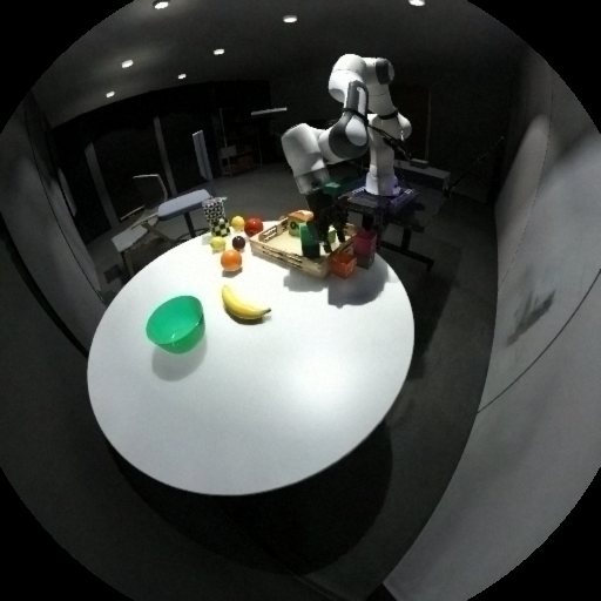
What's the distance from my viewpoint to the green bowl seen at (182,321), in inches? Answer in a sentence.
The picture puts the green bowl seen at (182,321) at a depth of 22.3 in.
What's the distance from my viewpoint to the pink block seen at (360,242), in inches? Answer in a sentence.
The picture puts the pink block seen at (360,242) at a depth of 25.5 in.
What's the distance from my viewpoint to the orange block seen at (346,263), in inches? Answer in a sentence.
The picture puts the orange block seen at (346,263) at a depth of 25.1 in.
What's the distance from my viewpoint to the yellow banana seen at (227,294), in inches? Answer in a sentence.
The picture puts the yellow banana seen at (227,294) at a depth of 23.8 in.
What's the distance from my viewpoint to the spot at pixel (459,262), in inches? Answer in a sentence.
The picture puts the spot at pixel (459,262) at a depth of 76.1 in.
